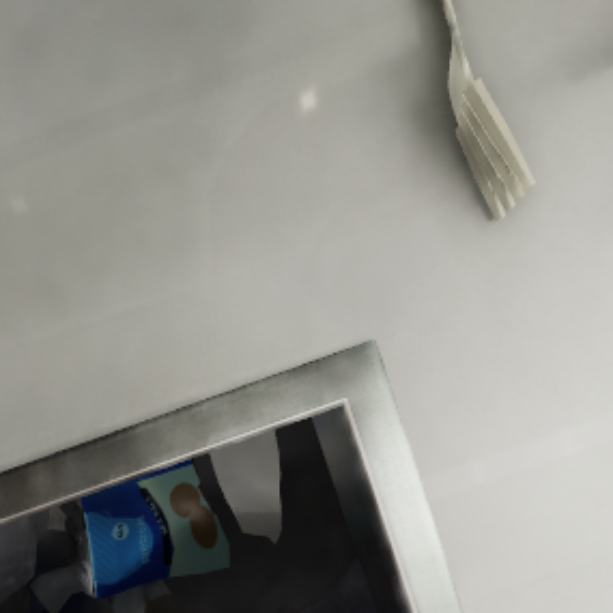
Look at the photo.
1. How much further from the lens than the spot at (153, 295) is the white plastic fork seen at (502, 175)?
23 millimetres.
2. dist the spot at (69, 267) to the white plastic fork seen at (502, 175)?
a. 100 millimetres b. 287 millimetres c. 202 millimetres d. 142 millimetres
d. 142 millimetres
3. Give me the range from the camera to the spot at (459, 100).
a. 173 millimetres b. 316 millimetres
a. 173 millimetres
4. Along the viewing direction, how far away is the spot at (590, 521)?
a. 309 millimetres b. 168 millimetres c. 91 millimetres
b. 168 millimetres
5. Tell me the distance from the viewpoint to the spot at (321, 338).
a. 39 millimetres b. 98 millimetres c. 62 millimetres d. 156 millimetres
d. 156 millimetres
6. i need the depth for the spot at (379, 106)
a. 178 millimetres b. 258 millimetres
a. 178 millimetres
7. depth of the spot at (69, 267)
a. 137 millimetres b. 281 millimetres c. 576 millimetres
a. 137 millimetres
